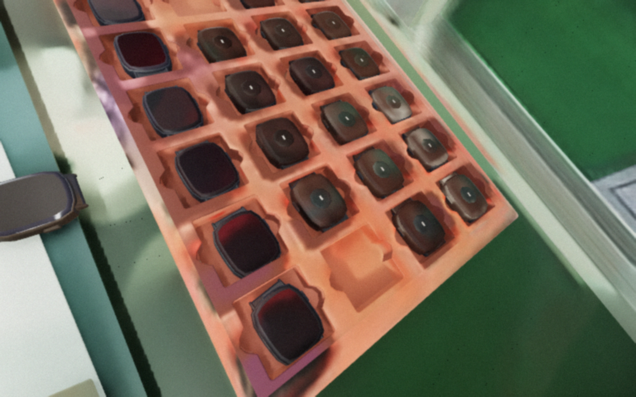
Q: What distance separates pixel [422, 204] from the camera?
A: about 10.7 inches
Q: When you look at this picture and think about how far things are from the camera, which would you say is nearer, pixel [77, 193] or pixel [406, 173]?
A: pixel [77, 193]
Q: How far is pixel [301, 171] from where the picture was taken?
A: about 9.6 inches
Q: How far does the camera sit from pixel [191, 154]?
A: about 8.8 inches
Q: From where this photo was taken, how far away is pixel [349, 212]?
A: about 10.3 inches
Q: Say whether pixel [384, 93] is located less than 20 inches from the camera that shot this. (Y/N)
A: Y
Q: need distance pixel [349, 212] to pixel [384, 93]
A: about 6.3 inches
